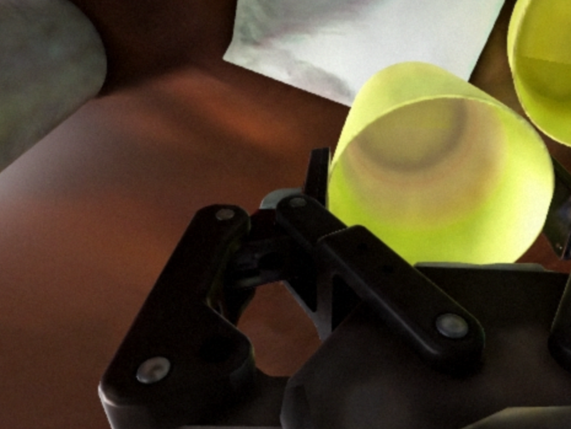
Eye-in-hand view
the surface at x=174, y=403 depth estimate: 76 mm
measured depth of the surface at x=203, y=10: 264 mm
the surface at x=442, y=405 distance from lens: 70 mm
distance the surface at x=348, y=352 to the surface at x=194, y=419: 28 mm
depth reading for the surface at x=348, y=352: 81 mm
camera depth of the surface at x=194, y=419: 79 mm
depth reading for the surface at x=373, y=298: 85 mm
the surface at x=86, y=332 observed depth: 422 mm
